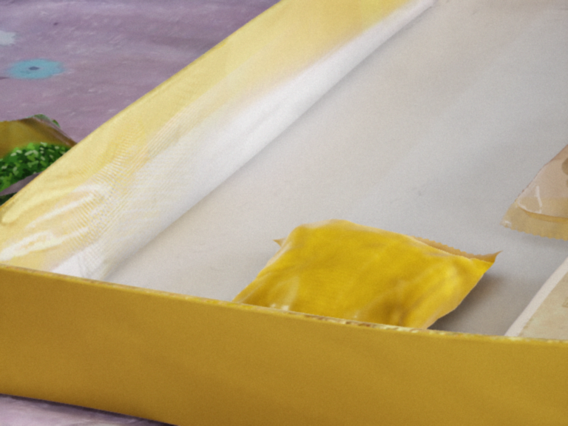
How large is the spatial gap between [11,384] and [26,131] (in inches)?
4.10

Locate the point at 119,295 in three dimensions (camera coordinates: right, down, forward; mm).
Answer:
(-39, 20, 446)

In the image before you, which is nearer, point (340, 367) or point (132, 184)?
point (340, 367)

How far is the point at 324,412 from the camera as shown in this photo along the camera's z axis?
0.434 m

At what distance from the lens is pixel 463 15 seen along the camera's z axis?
71.0 centimetres

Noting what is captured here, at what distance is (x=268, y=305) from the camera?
0.475 meters

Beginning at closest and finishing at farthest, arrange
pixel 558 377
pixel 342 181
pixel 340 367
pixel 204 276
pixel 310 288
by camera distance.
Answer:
1. pixel 558 377
2. pixel 340 367
3. pixel 310 288
4. pixel 204 276
5. pixel 342 181

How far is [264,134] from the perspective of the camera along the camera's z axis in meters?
0.616

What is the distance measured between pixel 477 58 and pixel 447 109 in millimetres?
47

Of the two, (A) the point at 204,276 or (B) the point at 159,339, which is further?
(A) the point at 204,276

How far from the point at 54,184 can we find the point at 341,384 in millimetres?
127

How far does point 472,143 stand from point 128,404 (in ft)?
0.579

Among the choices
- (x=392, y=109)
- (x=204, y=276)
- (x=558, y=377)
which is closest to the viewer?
(x=558, y=377)

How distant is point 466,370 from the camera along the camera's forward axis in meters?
0.407

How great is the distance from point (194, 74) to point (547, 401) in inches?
8.27

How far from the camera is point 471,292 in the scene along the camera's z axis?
1.658ft

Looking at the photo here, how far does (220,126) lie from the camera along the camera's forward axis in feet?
1.938

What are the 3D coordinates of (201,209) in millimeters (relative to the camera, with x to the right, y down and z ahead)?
(-25, -1, 577)

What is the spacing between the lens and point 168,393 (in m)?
0.459

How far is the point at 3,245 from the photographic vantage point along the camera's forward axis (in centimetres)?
49.8

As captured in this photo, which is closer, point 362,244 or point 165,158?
point 362,244

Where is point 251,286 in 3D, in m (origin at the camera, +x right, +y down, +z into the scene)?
(-0.008, 0.019, 0.482)
